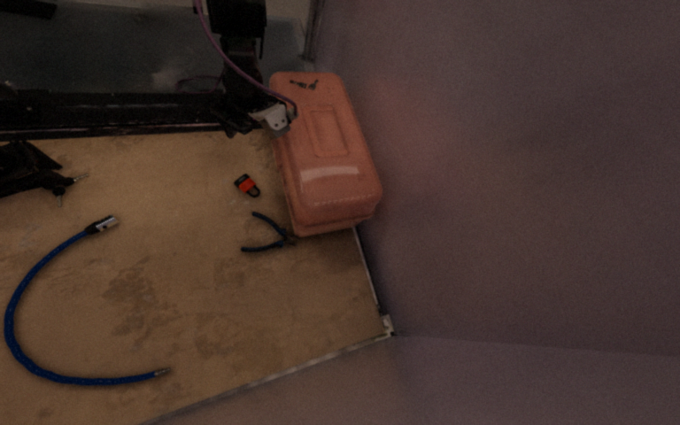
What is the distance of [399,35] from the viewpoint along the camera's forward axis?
55.2 cm

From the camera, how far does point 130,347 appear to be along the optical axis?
545 millimetres

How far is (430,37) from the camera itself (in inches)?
18.55

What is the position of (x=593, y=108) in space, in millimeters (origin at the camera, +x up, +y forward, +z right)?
(106, 262, 259)

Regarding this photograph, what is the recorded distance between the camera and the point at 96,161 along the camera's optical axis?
675 mm

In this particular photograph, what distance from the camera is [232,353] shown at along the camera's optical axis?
0.586 meters

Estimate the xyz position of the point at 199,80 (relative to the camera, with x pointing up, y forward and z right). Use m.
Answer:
(0.437, 0.849, -0.464)

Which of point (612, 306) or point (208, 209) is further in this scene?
point (208, 209)

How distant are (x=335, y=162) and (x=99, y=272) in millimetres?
591

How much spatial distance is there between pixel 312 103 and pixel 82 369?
0.754 m

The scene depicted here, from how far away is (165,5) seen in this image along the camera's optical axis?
36.87 inches

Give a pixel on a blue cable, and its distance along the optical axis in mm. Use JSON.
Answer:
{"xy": [12, 305], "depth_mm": 516}

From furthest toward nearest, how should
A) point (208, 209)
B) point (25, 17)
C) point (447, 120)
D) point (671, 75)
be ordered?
point (25, 17)
point (208, 209)
point (447, 120)
point (671, 75)

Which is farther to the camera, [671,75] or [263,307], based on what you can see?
[263,307]

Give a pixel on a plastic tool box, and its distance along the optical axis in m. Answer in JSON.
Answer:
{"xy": [313, 164], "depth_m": 0.585}

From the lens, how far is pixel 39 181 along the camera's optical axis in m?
0.571

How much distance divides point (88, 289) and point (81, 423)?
0.823ft

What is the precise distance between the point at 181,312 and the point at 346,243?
0.442 m

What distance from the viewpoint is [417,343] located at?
534 millimetres
